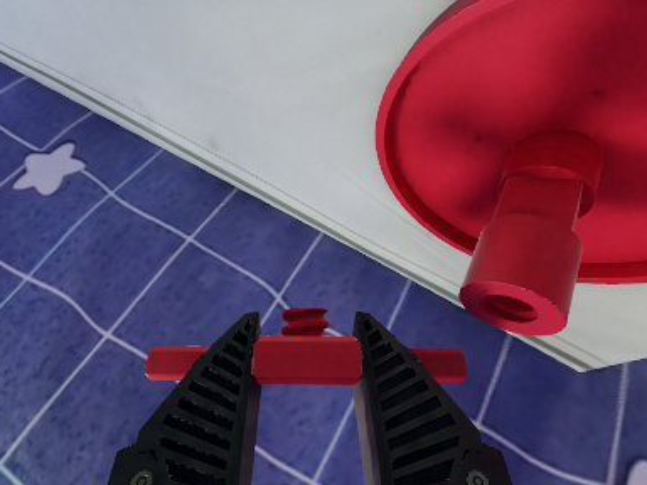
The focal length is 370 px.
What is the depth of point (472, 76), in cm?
18.9
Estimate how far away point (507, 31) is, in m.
0.166
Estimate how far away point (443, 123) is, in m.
0.219
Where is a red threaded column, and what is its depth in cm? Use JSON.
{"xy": [513, 278], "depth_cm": 15.1}
